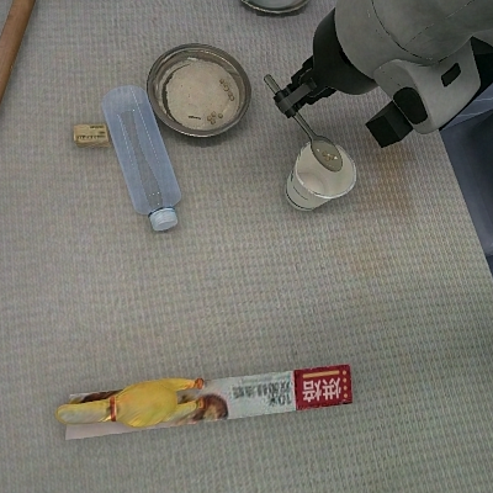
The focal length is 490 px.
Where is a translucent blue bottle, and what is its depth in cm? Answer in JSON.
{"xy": [133, 131], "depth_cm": 58.0}
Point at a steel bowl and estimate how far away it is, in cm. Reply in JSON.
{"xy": [210, 57], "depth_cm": 65.5}
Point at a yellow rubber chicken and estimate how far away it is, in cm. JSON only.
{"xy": [162, 399], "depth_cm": 49.4}
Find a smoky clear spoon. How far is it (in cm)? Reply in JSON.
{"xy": [317, 147], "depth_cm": 56.3}
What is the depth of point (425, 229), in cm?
66.4
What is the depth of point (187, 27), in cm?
70.0
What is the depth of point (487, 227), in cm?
86.0
